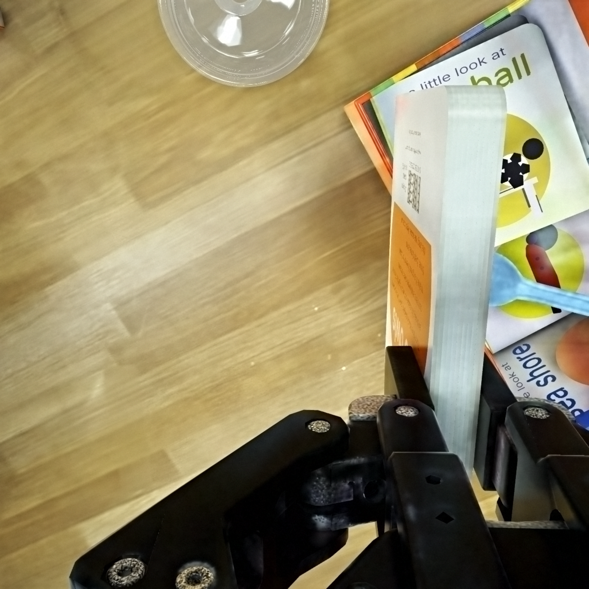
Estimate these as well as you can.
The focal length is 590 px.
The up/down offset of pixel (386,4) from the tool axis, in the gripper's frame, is 13 centimetres up.
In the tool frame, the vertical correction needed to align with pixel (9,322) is 6 centimetres down.
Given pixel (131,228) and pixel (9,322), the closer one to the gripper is pixel (131,228).
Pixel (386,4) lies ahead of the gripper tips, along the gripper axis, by 21 centimetres.
